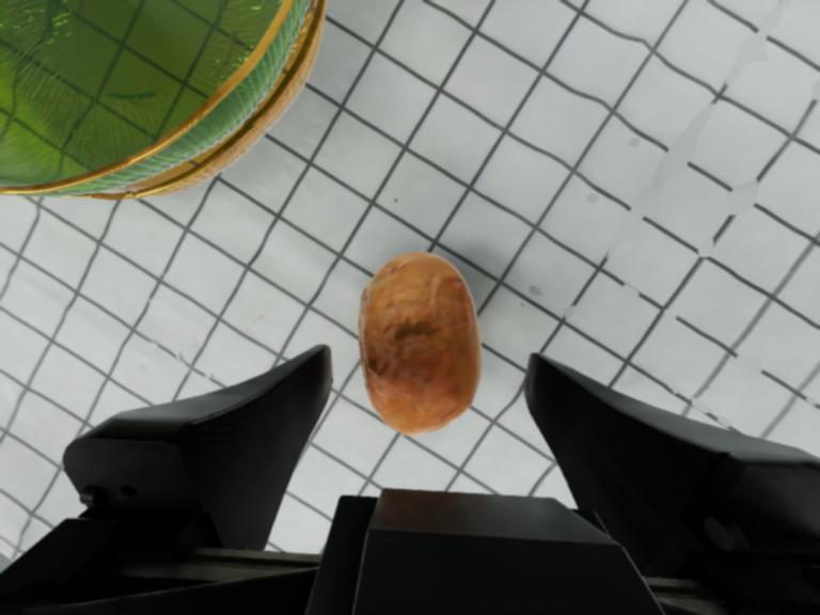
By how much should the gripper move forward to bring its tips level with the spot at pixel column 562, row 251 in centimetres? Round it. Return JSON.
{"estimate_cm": 6}

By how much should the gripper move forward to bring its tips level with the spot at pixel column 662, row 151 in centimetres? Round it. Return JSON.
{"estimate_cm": 7}

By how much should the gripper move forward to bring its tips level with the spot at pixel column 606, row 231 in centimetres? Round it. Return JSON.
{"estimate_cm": 6}

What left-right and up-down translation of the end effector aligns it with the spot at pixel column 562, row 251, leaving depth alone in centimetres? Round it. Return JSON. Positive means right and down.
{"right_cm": 8, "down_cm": -5}

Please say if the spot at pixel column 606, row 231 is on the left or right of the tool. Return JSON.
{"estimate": "right"}

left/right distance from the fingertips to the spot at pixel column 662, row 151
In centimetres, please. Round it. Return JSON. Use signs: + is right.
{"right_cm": 14}

